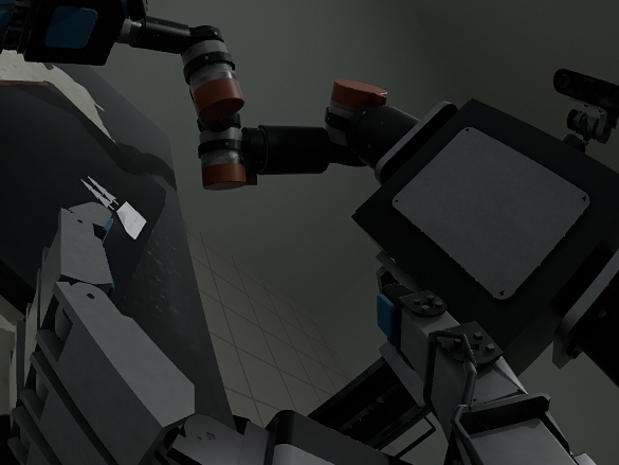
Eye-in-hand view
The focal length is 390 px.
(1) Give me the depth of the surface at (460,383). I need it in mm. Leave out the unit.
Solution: 129
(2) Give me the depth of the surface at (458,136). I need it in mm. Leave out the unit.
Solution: 541
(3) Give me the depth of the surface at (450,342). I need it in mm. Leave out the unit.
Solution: 149
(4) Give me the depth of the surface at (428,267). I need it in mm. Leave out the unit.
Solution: 470
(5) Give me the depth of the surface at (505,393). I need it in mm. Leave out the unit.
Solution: 120
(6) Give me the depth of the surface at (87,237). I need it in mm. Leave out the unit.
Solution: 146
